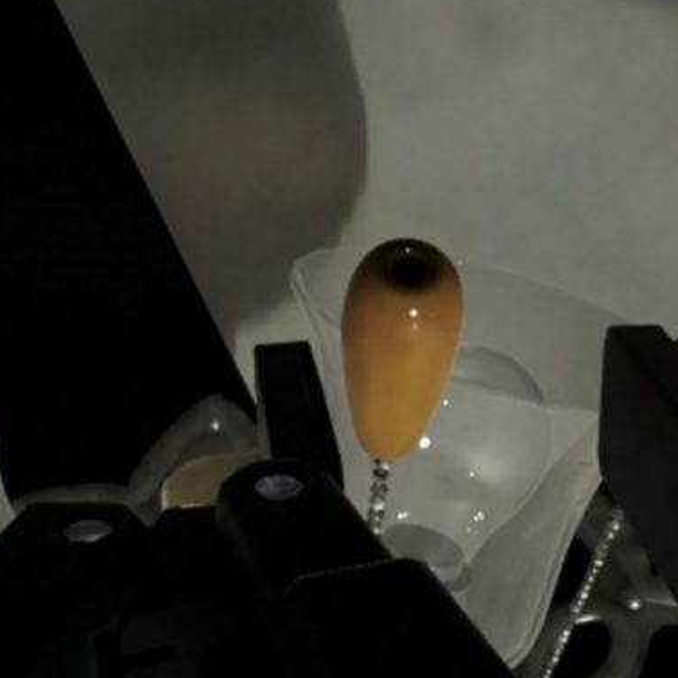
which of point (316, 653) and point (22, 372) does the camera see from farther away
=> point (22, 372)
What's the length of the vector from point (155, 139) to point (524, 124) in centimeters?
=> 29.7
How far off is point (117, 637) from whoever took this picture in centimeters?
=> 11.5
